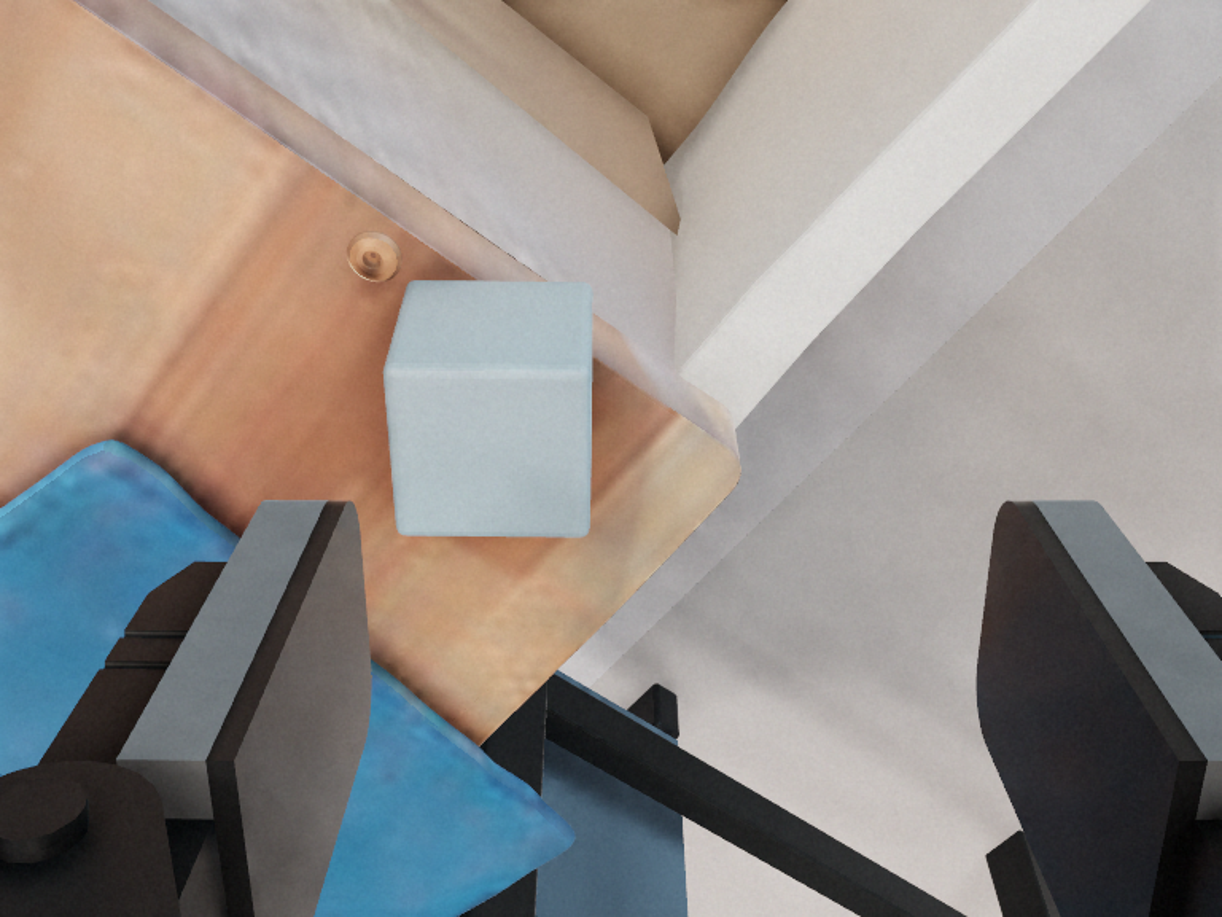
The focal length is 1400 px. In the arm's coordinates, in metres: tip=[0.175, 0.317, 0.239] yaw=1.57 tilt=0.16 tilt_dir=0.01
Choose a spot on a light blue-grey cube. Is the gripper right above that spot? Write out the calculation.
Light blue-grey cube: pixel (495, 430)
Spot straight below the gripper: (638, 21)
Gap right in the image ~ -0.019 m
Gap up in the image ~ -0.013 m
Image right, in the arm's axes = (cos(yaw), sin(yaw)) = (cos(1.57), sin(1.57)) = (0.001, 1.000)
Image up, in the arm's axes = (-sin(yaw), cos(yaw)) = (-1.000, 0.001)
Move = gap right * image right + gap up * image up = -0.019 * (0.001, 1.000) + (-0.013) * (-1.000, 0.001) = (0.013, -0.019) m
New position = tip + move = (0.175, 0.317) + (0.013, -0.019) = (0.188, 0.298) m
Distance to move = sqrt(0.013**2 + (-0.019)**2) = 0.023 m
Lined up (within 0.02 m)? 0.023 >= 0.02, so no
